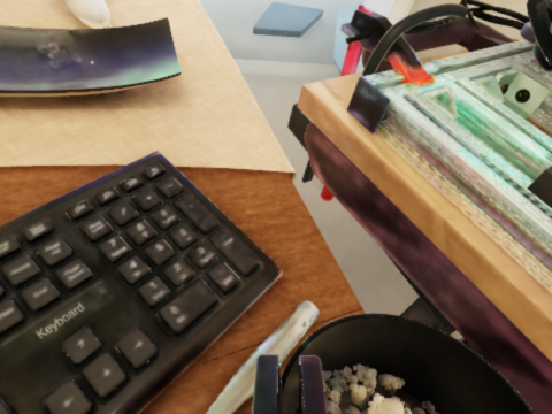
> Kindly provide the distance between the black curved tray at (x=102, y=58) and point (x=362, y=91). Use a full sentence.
The distance separating the black curved tray at (x=102, y=58) and point (x=362, y=91) is roughly 245 mm.
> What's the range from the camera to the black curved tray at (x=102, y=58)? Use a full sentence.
Seen from the camera, the black curved tray at (x=102, y=58) lies at a depth of 362 mm.
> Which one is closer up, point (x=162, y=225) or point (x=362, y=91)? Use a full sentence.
In this photo, of point (x=162, y=225) and point (x=362, y=91), the one closer to the camera is point (x=162, y=225).
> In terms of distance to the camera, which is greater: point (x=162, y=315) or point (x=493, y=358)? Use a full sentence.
Of point (x=162, y=315) and point (x=493, y=358), the camera is farther from point (x=493, y=358).
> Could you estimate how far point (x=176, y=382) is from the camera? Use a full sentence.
The depth of point (x=176, y=382) is 216 mm.
